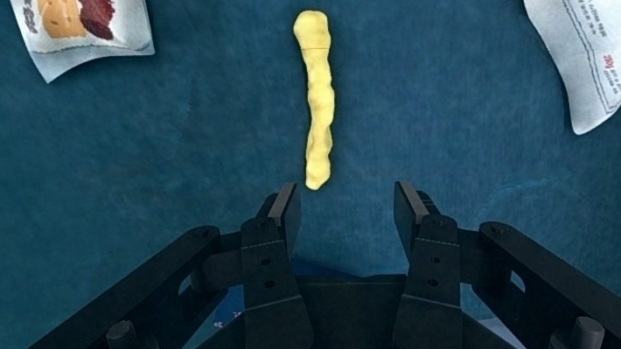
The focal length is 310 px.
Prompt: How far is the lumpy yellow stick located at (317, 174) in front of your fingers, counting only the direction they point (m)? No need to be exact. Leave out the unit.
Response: 0.10

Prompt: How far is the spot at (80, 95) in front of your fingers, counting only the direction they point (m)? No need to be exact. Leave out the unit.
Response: 0.09

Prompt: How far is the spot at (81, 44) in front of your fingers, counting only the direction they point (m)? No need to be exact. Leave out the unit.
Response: 0.07

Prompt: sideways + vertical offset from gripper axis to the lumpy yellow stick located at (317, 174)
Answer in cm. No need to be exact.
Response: left 2, then down 2

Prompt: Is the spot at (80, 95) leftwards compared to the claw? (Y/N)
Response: Y

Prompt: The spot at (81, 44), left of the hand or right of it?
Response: left

